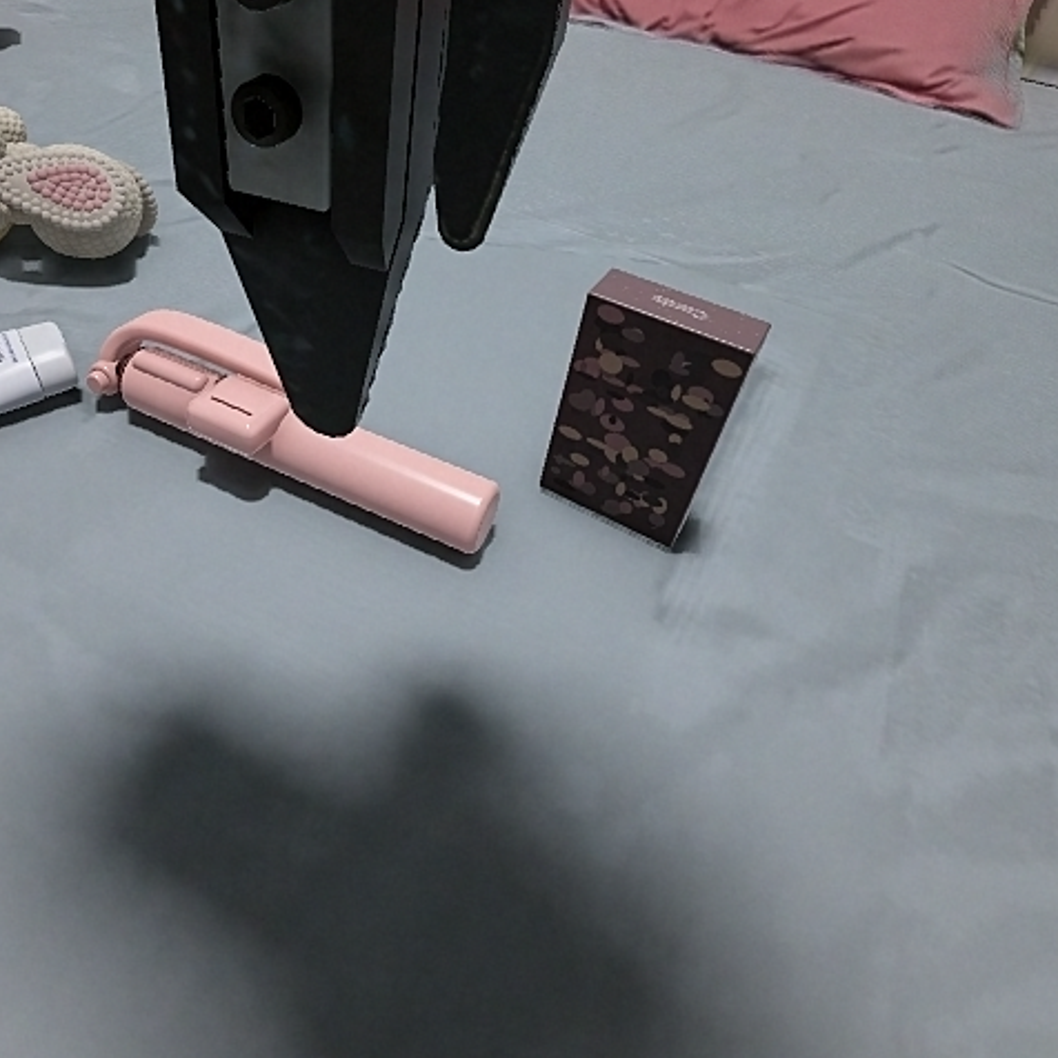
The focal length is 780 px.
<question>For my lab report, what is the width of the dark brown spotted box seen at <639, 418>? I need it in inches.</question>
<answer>2.2 inches</answer>
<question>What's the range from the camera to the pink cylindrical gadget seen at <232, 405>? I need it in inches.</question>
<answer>11.1 inches</answer>
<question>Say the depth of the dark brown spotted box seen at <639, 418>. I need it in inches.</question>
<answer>10.5 inches</answer>
